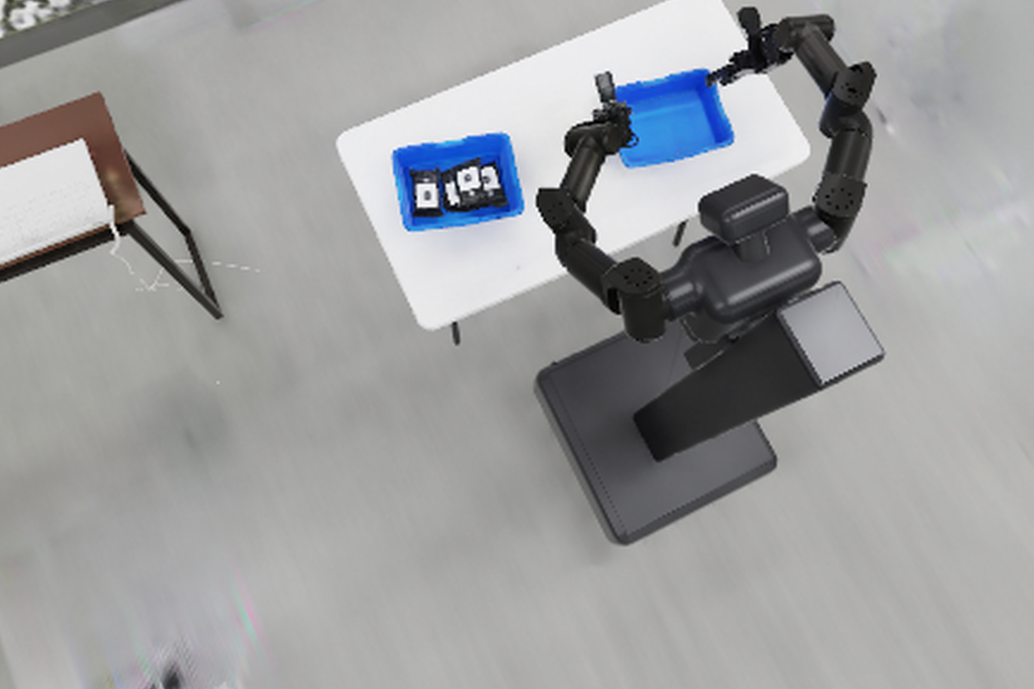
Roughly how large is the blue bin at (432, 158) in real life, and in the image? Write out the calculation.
Real size ≈ 31.5 cm
Edges: (397, 192), (516, 172)
Apparent size = sqrt((516 - 397)^2 + (192 - 172)^2) = 121 px
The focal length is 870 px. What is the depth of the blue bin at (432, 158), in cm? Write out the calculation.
Distance = focal length * real size / apparent size = 870 * 31.5 / 121 = 226.5 cm
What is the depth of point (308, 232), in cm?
308.5
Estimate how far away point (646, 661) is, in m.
2.763
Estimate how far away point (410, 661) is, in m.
2.726
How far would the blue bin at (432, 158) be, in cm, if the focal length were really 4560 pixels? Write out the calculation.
Distance = focal length * real size / apparent size = 4560 * 31.5 / 121 = 1187.1 cm
